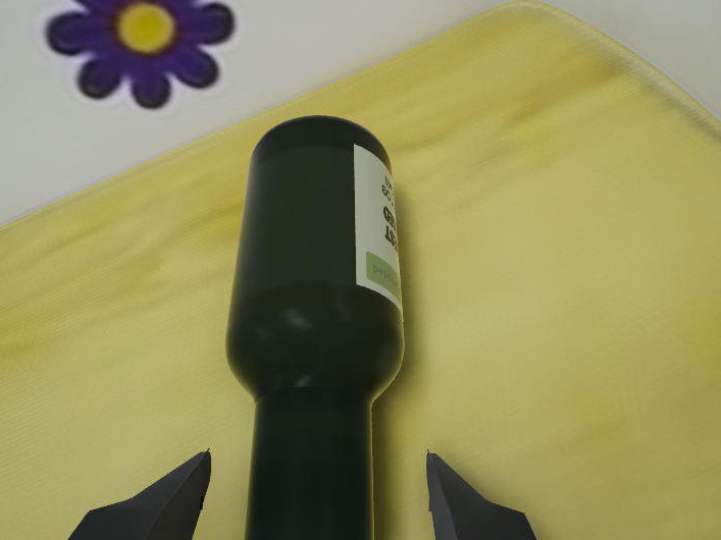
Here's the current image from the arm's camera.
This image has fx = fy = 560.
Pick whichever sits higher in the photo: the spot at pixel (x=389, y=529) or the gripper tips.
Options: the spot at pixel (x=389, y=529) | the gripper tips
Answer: the gripper tips
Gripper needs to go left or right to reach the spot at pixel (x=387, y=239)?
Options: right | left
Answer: right
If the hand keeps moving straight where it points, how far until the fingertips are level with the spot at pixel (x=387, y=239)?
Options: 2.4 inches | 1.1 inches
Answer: 1.1 inches
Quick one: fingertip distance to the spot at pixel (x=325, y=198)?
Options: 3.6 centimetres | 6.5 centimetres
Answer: 6.5 centimetres
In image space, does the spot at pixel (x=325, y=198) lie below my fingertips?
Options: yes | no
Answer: no
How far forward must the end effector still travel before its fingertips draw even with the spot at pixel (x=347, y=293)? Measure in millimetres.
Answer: 7 millimetres
